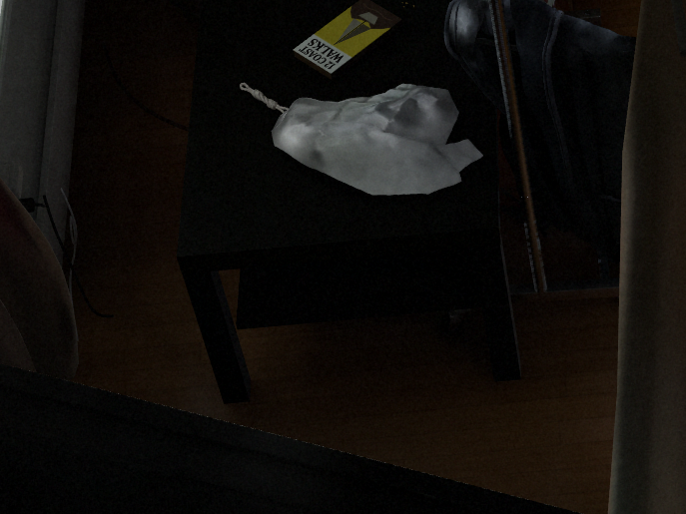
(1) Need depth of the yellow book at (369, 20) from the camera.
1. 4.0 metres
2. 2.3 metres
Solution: 1. 4.0 metres
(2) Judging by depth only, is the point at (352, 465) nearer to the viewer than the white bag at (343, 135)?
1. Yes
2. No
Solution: 1. Yes
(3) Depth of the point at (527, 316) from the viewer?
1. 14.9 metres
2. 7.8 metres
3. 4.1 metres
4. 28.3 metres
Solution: 3. 4.1 metres
